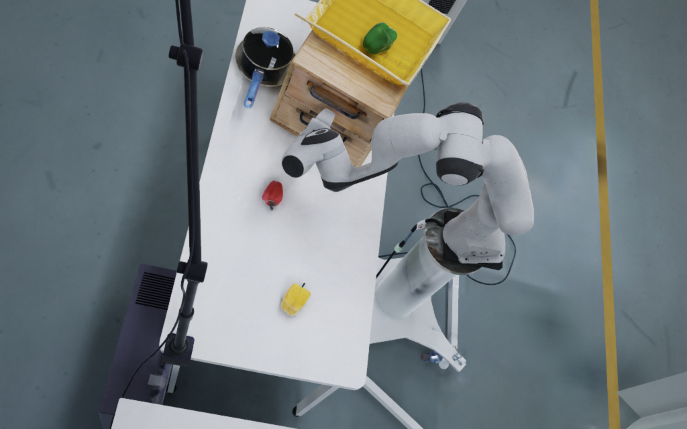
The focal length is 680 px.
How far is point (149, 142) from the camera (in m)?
2.95
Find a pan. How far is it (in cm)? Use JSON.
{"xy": [262, 76], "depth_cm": 223.4}
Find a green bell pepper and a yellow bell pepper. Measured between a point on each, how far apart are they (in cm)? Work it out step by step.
Green bell pepper: at (377, 37), depth ≈ 202.3 cm
Yellow bell pepper: at (294, 299), depth ≈ 196.5 cm
Offset across the image ≈ 81.2 cm
Depth offset = 202.3 - 196.5 = 5.8 cm
Distance = sqrt(offset across the image^2 + depth offset^2) = sqrt(81.2^2 + 5.8^2) = 81.4 cm
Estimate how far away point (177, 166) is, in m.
2.94
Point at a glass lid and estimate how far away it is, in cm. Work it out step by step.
Location: (264, 48)
Edges: (243, 40), (293, 56)
Apparent span = sqrt((293 - 243)^2 + (56 - 40)^2) = 52 px
Physical span ≈ 17.4 cm
Depth = focal length * physical span / apparent span = 680 * 17.4 / 52 = 227.5 cm
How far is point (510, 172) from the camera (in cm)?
175.7
